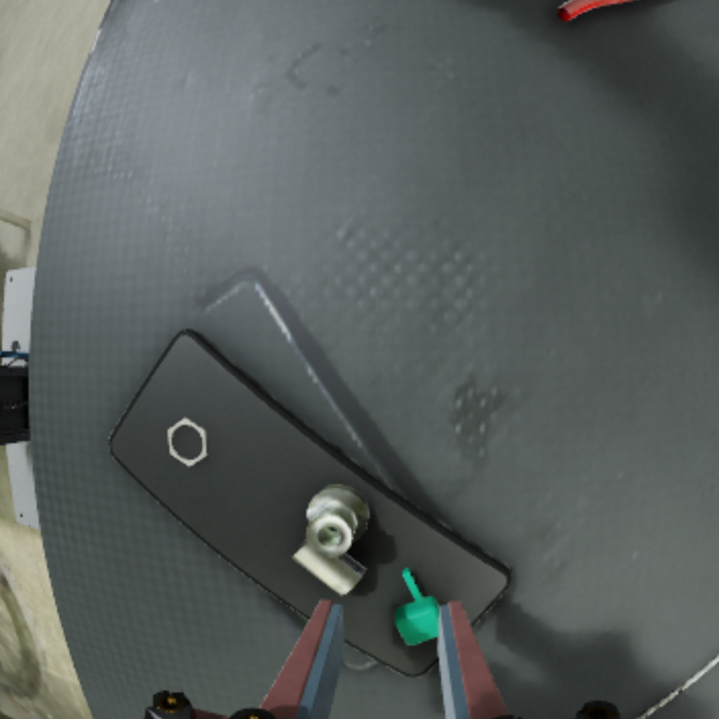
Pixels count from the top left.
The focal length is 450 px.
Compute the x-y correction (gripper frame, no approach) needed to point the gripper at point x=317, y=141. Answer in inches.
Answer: Left by 1.4 in, then up by 7.5 in
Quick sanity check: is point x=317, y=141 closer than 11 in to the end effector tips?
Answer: Yes
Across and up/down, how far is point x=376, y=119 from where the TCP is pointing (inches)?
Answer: Left by 0.3 in, then up by 7.9 in
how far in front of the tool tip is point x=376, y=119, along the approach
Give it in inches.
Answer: 2.0 in
